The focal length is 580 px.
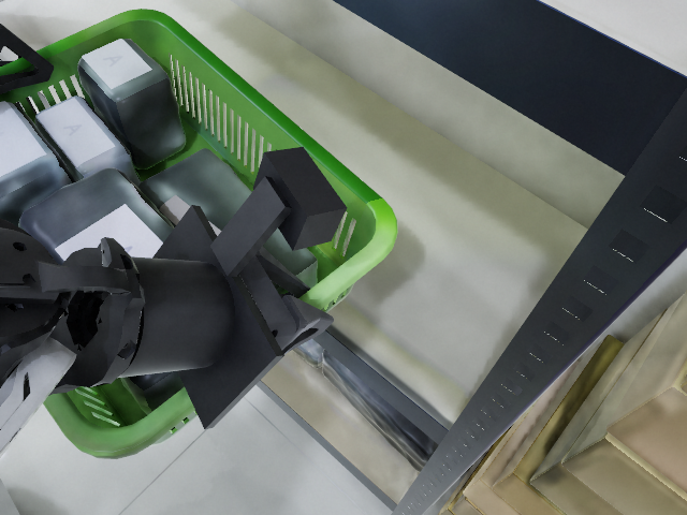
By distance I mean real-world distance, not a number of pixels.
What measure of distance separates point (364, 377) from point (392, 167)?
0.859ft

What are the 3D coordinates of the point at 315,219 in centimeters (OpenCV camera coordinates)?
(-1.3, -1.7, 26.1)

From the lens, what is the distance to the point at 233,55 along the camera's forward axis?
0.816 meters

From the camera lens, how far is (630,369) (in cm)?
59.6

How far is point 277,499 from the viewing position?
1.047 metres

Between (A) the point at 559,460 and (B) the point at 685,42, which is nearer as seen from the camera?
(B) the point at 685,42

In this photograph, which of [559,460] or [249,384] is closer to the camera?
[249,384]

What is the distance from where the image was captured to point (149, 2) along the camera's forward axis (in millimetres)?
870

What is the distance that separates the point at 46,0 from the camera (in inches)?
34.00

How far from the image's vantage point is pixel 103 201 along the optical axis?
42.4cm

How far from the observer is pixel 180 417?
342 mm

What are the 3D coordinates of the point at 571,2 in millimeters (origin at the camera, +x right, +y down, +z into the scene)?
(84, -94, 215)

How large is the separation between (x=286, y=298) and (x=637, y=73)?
19.4cm

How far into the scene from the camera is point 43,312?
0.693ft

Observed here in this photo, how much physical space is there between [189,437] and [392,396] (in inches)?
25.08

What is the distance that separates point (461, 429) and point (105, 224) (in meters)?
0.343

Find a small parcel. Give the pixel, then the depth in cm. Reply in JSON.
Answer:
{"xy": [141, 86], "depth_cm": 47.3}

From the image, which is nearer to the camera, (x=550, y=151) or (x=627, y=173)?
(x=627, y=173)
